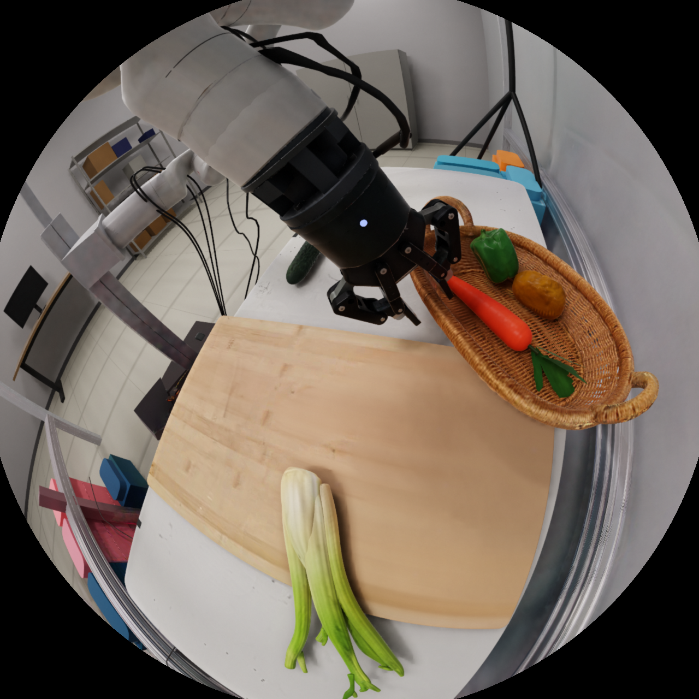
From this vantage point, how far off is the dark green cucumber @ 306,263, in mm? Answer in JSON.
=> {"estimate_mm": 453}
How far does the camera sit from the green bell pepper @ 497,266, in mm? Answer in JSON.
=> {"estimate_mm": 320}
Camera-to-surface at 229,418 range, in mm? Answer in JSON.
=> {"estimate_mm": 331}
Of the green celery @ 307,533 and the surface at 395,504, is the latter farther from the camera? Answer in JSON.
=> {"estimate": true}
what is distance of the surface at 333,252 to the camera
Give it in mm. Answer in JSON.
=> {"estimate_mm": 159}
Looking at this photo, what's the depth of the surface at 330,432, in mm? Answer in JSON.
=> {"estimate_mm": 294}
